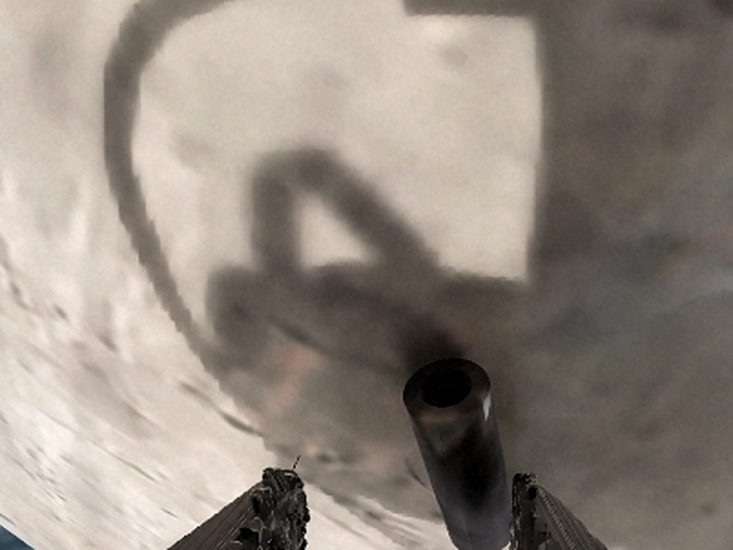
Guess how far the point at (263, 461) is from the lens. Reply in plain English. The point at (263, 461) appears at a camera distance of 139 millimeters.
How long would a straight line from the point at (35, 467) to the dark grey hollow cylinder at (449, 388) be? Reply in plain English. The actual distance between the point at (35, 467) and the dark grey hollow cylinder at (449, 388) is close to 196 millimeters.
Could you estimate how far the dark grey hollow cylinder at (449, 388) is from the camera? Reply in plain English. The picture puts the dark grey hollow cylinder at (449, 388) at a depth of 97 millimeters.
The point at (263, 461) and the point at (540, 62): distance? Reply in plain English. Measured point to point, the point at (263, 461) and the point at (540, 62) are 110 millimeters apart.
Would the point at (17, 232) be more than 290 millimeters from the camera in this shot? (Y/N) N.
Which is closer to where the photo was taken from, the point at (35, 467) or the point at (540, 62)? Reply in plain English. Of the point at (540, 62) and the point at (35, 467), the one nearer the lens is the point at (540, 62).
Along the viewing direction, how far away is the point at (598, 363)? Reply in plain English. From the lens, the point at (598, 363) is about 88 millimeters away.
